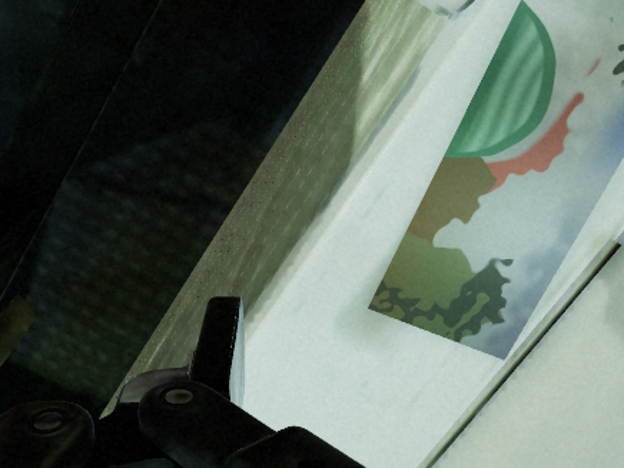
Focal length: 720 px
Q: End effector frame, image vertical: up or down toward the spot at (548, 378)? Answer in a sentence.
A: I'd say down.
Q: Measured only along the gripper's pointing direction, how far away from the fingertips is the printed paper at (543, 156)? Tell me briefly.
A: 0.171 m ahead.
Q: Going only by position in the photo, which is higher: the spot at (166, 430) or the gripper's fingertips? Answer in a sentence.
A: The gripper's fingertips are higher in the photo.
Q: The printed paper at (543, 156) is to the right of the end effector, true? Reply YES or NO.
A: YES.
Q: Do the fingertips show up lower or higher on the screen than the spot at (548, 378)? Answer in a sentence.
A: The fingertips are higher in the picture.
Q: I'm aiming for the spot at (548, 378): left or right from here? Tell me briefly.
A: Looks like right.
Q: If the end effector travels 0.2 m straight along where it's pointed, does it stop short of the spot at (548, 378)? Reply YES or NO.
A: NO.
